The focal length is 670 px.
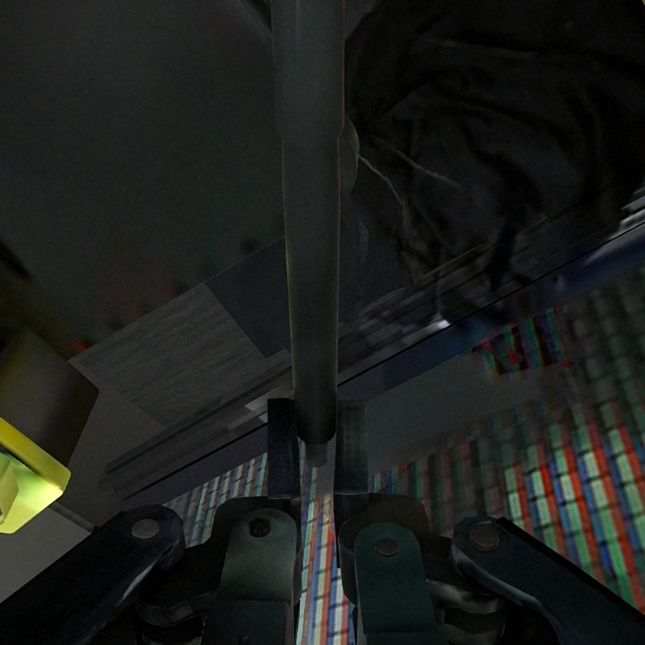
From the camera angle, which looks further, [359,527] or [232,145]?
[232,145]

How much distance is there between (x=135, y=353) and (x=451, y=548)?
153.2 cm

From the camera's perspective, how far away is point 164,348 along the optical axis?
1.56 meters

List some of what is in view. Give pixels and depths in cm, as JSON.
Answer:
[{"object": "pen", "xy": [306, 89], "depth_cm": 9.7}]

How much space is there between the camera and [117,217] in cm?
27.7

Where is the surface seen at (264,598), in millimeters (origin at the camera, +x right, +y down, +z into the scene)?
(-9, 45, 109)

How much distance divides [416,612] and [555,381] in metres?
1.01

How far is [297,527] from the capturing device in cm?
13.3

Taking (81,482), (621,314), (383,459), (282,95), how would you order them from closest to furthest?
(282,95) < (621,314) < (383,459) < (81,482)

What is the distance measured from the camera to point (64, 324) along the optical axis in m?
0.32

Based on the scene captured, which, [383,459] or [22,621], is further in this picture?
[383,459]

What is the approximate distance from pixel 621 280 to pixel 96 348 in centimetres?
114.0

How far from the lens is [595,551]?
84.3 centimetres

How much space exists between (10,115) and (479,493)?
91.7cm

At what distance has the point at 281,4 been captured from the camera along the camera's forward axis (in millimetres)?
90

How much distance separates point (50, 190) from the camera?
0.27m

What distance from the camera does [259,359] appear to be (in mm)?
1554

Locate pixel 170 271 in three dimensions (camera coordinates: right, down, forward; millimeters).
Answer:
(-67, -22, 294)
